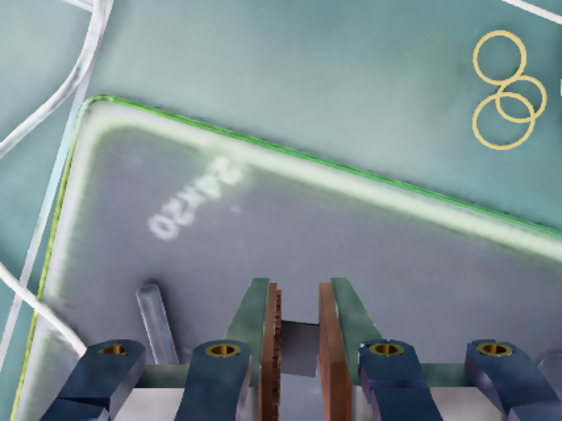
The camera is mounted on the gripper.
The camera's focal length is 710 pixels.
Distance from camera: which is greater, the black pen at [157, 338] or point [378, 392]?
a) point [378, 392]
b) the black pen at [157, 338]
b) the black pen at [157, 338]
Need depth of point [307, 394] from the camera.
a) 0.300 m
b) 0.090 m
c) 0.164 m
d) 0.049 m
a) 0.300 m
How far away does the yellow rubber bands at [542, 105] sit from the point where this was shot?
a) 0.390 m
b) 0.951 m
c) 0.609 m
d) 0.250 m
d) 0.250 m
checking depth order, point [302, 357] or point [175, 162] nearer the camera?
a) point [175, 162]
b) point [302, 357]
b) point [302, 357]
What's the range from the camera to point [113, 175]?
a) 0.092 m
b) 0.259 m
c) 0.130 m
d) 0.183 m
b) 0.259 m
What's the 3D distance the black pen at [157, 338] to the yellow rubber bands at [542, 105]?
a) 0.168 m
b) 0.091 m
a) 0.168 m
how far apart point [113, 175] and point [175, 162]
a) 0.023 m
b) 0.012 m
a) 0.023 m
